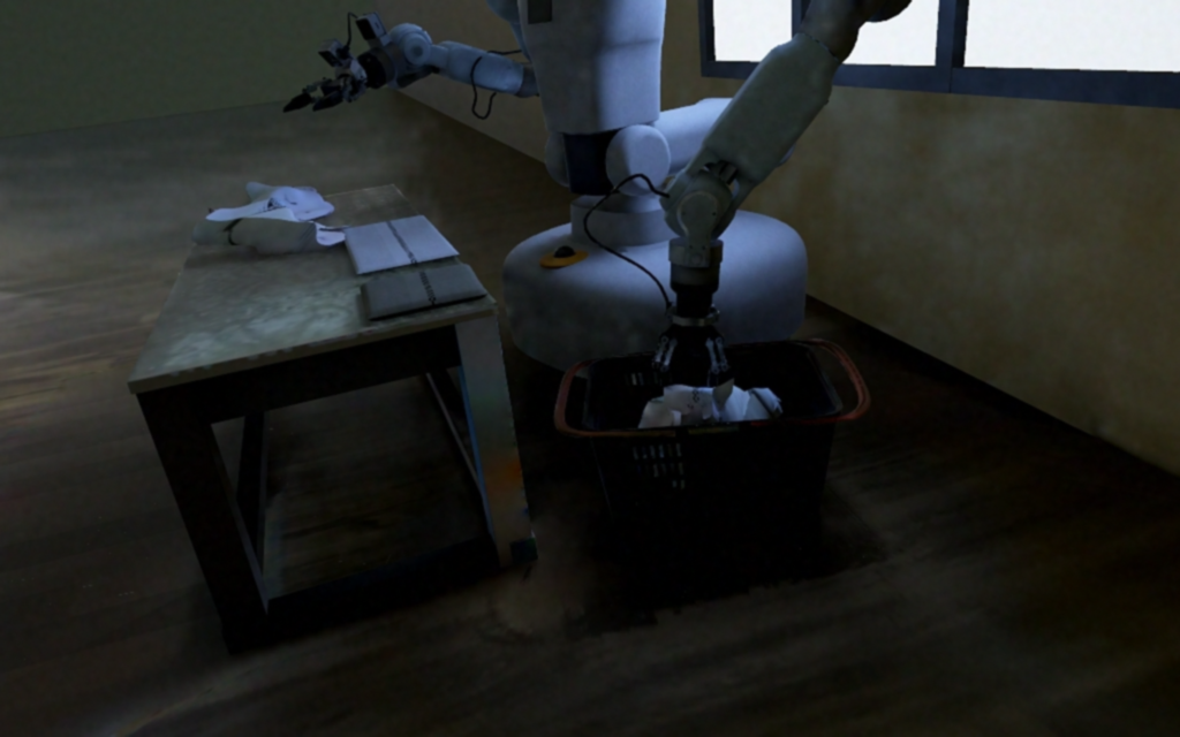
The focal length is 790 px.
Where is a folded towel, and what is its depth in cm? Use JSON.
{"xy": [385, 302], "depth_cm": 94.7}
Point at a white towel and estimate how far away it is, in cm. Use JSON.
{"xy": [424, 241], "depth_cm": 123.6}
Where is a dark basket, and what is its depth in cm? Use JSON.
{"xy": [764, 480], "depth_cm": 121.2}
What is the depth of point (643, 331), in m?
1.356
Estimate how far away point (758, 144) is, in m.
1.024
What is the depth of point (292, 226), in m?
1.270
